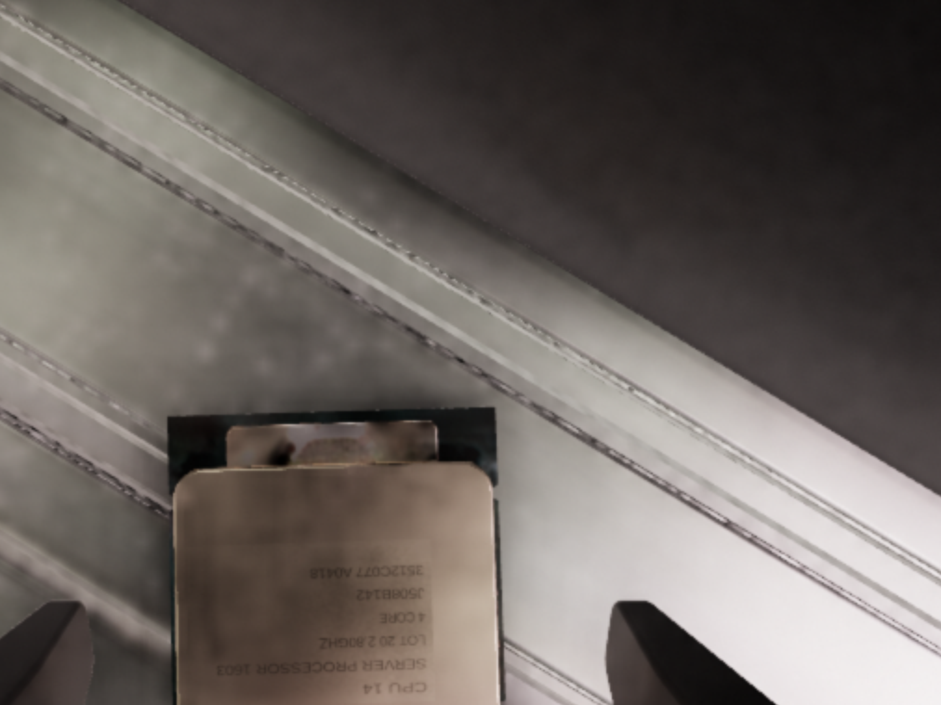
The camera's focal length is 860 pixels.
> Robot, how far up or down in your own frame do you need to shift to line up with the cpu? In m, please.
0.001 metres up
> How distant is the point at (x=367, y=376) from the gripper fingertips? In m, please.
0.035 metres
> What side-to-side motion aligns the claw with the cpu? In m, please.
0.004 metres to the left
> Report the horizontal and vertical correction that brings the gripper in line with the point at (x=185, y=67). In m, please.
0.024 metres to the left, 0.062 metres up
